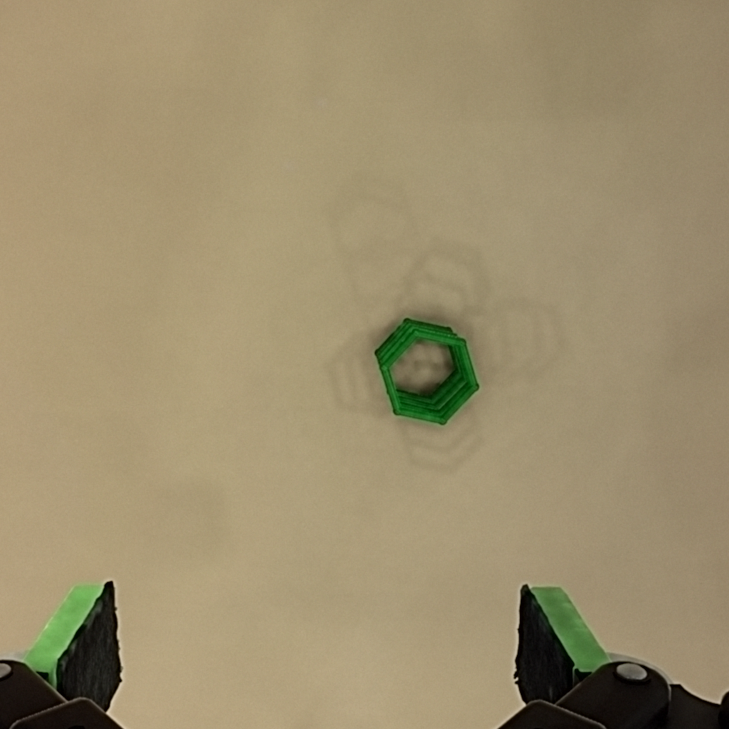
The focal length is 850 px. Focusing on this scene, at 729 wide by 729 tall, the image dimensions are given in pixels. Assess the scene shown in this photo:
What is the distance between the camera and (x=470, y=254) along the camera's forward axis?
1.130ft

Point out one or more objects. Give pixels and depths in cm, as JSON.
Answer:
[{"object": "spring", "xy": [390, 353], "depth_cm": 32.2}]

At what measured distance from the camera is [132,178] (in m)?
0.34

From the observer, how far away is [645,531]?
0.36m

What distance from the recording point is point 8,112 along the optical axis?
0.33 metres

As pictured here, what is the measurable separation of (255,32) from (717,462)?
0.839ft

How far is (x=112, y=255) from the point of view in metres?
0.34

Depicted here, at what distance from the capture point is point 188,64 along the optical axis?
330 mm

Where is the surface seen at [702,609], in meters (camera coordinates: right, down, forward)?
(0.146, 0.106, 0.370)

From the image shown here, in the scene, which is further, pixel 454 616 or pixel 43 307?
pixel 454 616

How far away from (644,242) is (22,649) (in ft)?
1.03

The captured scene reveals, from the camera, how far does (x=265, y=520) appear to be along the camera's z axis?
35.8 centimetres

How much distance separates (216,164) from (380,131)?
6.5cm

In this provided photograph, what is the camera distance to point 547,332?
350 millimetres

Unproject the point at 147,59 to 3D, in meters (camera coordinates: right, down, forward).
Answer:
(-0.083, -0.117, 0.329)

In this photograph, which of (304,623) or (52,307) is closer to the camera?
(52,307)

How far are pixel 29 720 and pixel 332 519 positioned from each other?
0.815 ft
